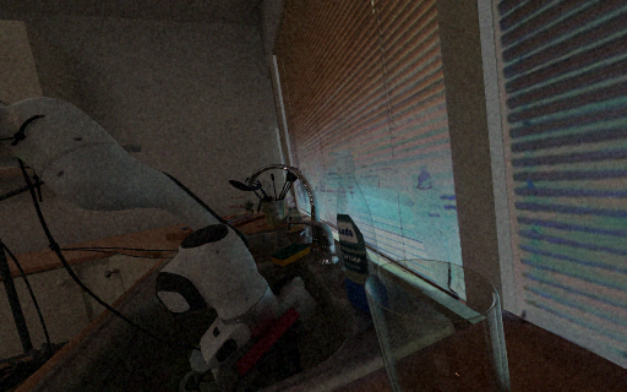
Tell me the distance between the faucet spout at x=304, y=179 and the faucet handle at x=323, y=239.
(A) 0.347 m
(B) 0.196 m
(B)
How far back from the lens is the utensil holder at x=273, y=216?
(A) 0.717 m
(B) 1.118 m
(B)
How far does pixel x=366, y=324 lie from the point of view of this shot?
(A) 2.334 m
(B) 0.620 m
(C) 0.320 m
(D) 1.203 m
(C)
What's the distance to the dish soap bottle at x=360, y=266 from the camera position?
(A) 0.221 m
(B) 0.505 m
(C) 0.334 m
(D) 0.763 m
(C)
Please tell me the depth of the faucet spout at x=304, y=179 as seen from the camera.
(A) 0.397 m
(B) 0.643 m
(B)
